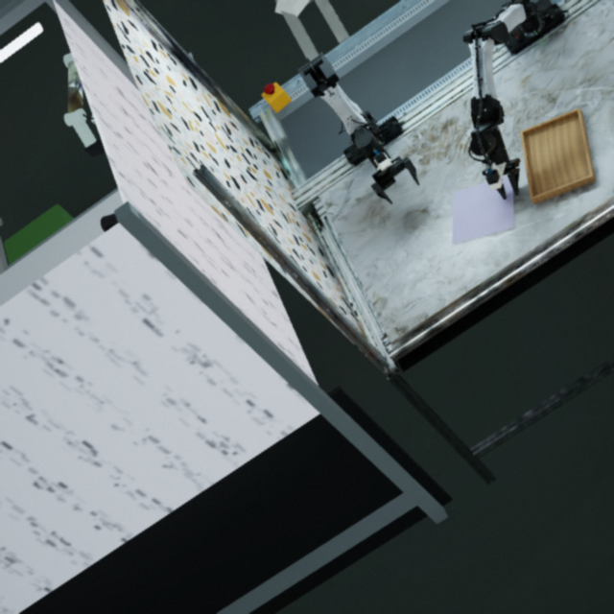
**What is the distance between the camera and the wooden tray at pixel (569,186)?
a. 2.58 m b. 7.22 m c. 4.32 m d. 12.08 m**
c

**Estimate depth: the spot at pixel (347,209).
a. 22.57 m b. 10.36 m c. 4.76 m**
c

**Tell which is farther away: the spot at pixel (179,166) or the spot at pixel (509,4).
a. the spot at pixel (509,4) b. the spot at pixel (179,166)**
a

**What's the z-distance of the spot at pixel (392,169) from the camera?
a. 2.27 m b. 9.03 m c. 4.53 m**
c

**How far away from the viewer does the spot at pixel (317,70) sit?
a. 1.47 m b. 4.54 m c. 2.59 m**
b

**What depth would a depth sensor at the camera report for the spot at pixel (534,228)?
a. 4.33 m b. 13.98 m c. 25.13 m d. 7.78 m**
a

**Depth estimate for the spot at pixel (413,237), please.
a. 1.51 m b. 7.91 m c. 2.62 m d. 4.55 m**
d

